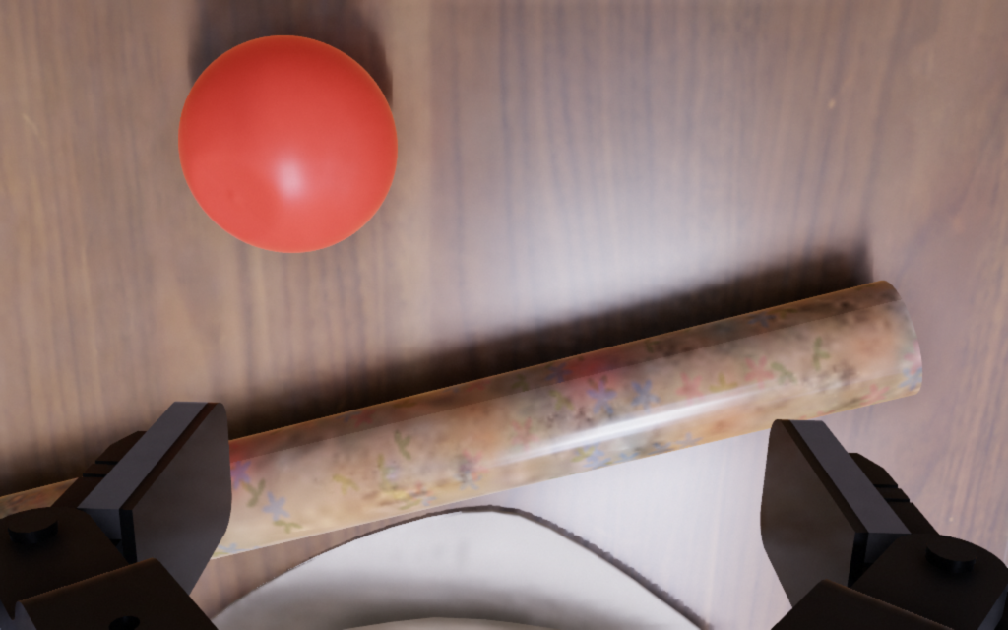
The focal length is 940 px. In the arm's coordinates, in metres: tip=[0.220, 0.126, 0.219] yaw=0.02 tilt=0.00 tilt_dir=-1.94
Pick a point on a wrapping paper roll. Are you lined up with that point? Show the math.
Wrapping paper roll: pixel (579, 425)
Spot straight below the gripper: (506, 236)
Offset right in the picture ≈ 0.025 m
Offset up in the picture ≈ -0.052 m
Picture right, in the arm's axes = (cos(yaw), sin(yaw)) = (cos(0.02), sin(0.02)) = (1.000, 0.020)
Picture up, in the arm's axes = (-sin(yaw), cos(yaw)) = (-0.020, 1.000)
Move = offset right × picture right + offset up × picture up = 0.025 × (1.000, 0.020) + (-0.052) × (-0.020, 1.000) = (0.026, -0.051) m
New position = tip + move = (0.220, 0.126) + (0.026, -0.051) = (0.246, 0.075) m
Distance to move = √(0.026² + (-0.051)²) = 0.057 m
Lined up (within 0.02 m)? 0.057 ≥ 0.02, so no
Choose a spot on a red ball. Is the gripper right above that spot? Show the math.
Red ball: pixel (306, 148)
Spot straight below the gripper: (506, 236)
Offset right in the picture ≈ -0.052 m
Offset up in the picture ≈ 0.035 m
Picture right, in the arm's axes = (cos(yaw), sin(yaw)) = (cos(0.02), sin(0.02)) = (1.000, 0.020)
Picture up, in the arm's axes = (-sin(yaw), cos(yaw)) = (-0.020, 1.000)
Move = offset right × picture right + offset up × picture up = -0.052 × (1.000, 0.020) + 0.035 × (-0.020, 1.000) = (-0.053, 0.034) m
New position = tip + move = (0.220, 0.126) + (-0.053, 0.034) = (0.167, 0.160) m
Distance to move = √((-0.053)² + 0.034²) = 0.063 m
Lined up (within 0.02 m)? 0.063 ≥ 0.02, so no
